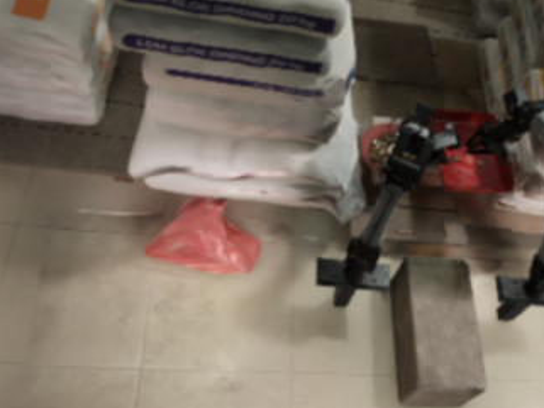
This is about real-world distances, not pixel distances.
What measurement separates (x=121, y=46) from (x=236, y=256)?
27.18 inches

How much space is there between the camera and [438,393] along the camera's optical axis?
1.587 meters

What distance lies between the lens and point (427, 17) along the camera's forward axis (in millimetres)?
2481

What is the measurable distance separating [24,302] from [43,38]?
723 mm

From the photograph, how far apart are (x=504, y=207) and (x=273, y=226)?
0.771m

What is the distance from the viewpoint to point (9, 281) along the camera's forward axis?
5.858 feet

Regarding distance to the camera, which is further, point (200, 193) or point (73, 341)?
point (200, 193)

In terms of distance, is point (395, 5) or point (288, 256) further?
point (395, 5)

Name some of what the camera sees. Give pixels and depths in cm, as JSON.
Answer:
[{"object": "red plastic bag", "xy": [204, 222], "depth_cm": 177.9}, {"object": "grey rectangular stool", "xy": [441, 344], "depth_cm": 162.3}]

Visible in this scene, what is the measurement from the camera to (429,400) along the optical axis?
1653 millimetres

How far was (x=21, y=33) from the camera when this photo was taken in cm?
168.0

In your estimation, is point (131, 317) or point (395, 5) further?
point (395, 5)

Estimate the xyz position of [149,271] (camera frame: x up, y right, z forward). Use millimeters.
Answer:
(-201, -358, 1845)

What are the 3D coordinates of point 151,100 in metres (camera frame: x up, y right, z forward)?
(0.268, -0.309, 1.613)

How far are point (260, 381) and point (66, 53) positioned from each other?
41.13 inches

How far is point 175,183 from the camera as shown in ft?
5.968

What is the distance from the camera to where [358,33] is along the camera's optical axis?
2.372m

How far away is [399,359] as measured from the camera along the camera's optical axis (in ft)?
5.707
